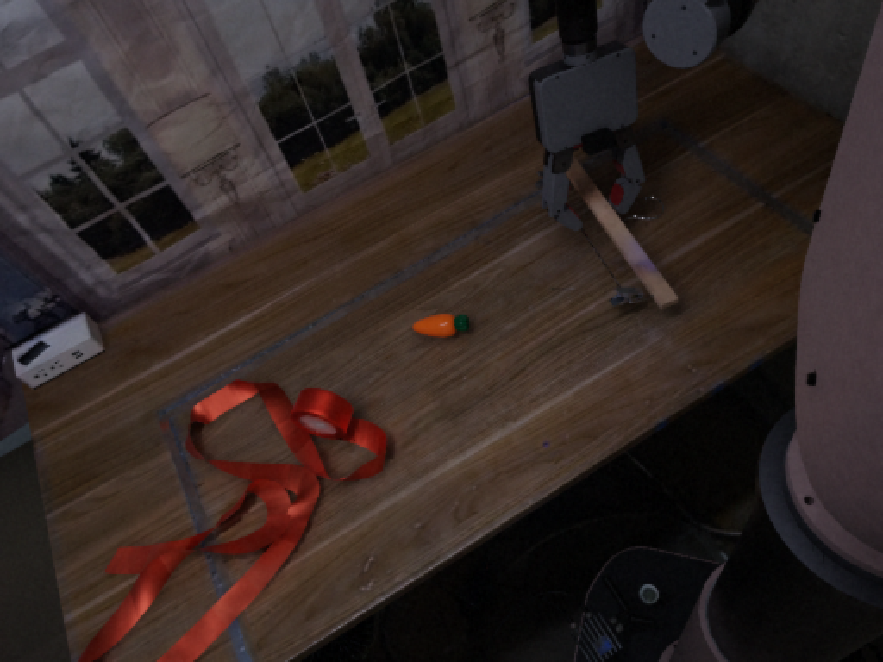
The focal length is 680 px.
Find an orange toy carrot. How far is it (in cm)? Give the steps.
Position in the image: (421, 326)
Endpoints: (413, 325), (468, 325)
Apparent span = 468 - 413 = 55 px
Real span: about 9.0 cm
Distance = focal length * real span / apparent span = 680 * 9.0 / 55 = 111.3 cm
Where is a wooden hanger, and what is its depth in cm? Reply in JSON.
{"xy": [628, 243], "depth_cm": 106.0}
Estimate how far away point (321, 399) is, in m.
0.977
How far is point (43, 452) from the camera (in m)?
1.124
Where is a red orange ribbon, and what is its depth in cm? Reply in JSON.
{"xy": [318, 404], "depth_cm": 97.2}
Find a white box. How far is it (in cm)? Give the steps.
Position in the image: (68, 349)
Endpoints: (46, 331), (68, 371)
Apparent span = sqrt((68 - 46)^2 + (371 - 331)^2) = 46 px
Real span: about 8.4 cm
Distance = focal length * real span / apparent span = 680 * 8.4 / 46 = 124.2 cm
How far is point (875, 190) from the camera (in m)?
0.248
